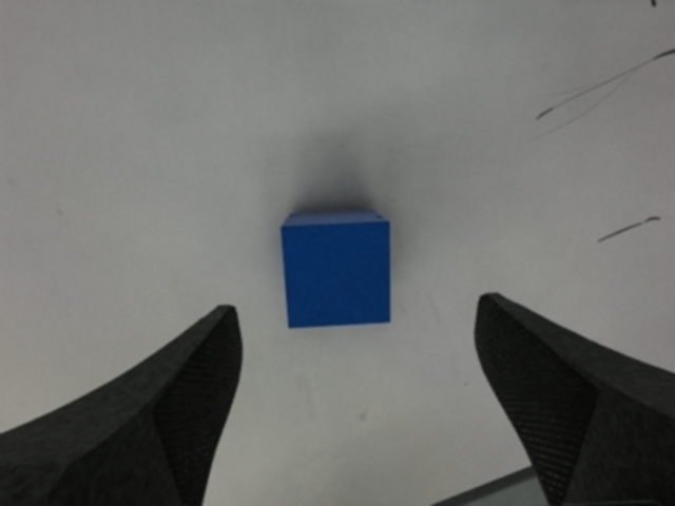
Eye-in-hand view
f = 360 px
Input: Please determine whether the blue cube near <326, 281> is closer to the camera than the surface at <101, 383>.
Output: yes
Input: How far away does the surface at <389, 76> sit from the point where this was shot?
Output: 193 millimeters
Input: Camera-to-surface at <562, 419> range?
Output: 75 millimeters
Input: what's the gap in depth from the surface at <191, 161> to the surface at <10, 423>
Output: 30 millimeters
